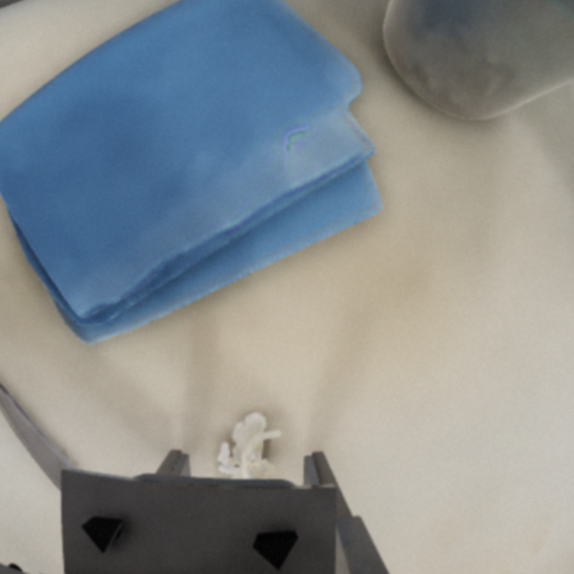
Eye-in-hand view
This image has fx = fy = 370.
Check whether the distance from the camera to the folded blue cloth at [153, 137] is below 30cm. True or false?
True
Give me the range from the camera to the food scraps at [248, 456]. Measure in cm. Number only.
13.3
I want the depth gap: how far behind pixel [564, 71] is the silver knife at [53, 459] (cm)? Number only.
5.3
At what distance from the camera does pixel [428, 34] appear (cm)? Number only.
10.1
